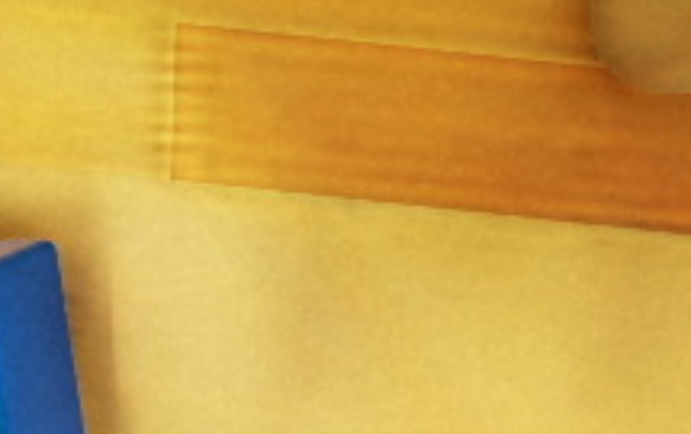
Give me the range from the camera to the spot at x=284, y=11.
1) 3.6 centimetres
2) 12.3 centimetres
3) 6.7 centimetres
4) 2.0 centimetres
2
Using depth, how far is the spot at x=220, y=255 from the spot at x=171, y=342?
2.2 centimetres
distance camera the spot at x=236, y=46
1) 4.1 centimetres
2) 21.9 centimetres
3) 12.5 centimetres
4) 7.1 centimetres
3
